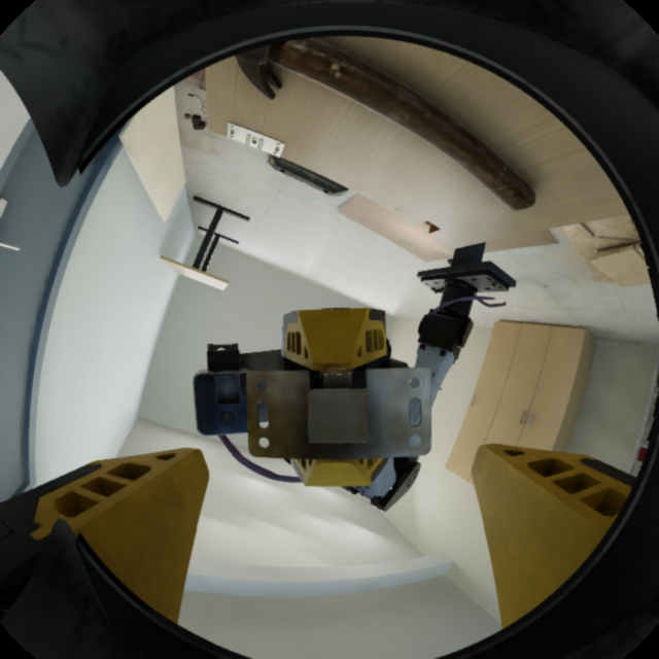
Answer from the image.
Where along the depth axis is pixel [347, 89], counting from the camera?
175 mm.
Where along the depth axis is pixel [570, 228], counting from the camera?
1097 mm.
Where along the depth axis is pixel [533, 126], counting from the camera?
156 mm.
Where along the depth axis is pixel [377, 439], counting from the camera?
114 mm.
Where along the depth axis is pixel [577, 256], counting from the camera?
1355 mm.
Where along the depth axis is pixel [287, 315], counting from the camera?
166 mm.
